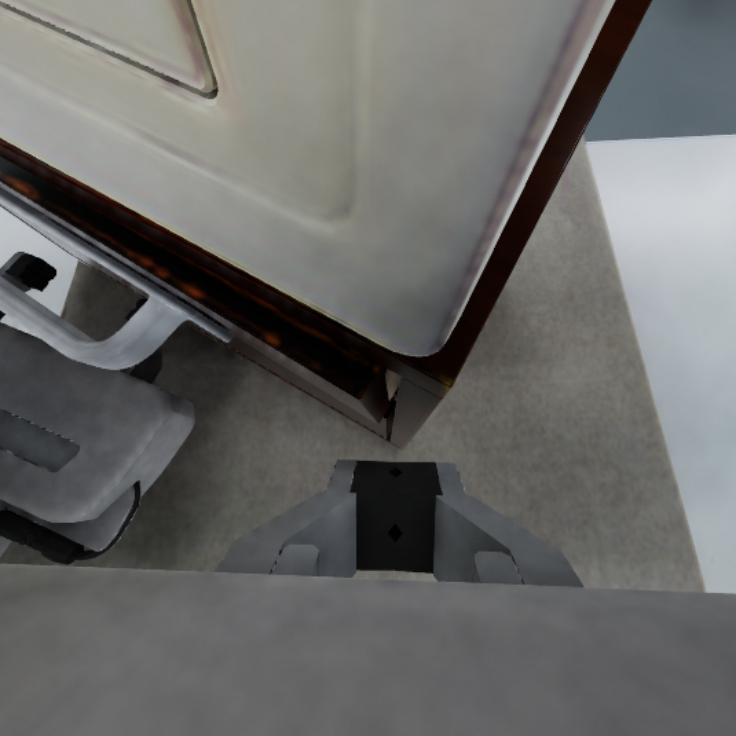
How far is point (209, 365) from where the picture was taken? Point (209, 365) appears at a camera distance of 29.9 centimetres.
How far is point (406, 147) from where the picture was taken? Point (406, 147) appears at a camera distance of 3.2 centimetres.
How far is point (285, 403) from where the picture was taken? Point (285, 403) appears at a camera distance of 28.7 centimetres.
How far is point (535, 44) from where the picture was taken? Point (535, 44) appears at a camera distance of 2.1 centimetres.
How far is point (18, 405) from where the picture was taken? Point (18, 405) appears at a camera distance of 19.1 centimetres.
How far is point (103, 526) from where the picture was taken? Point (103, 526) appears at a camera distance of 18.4 centimetres.
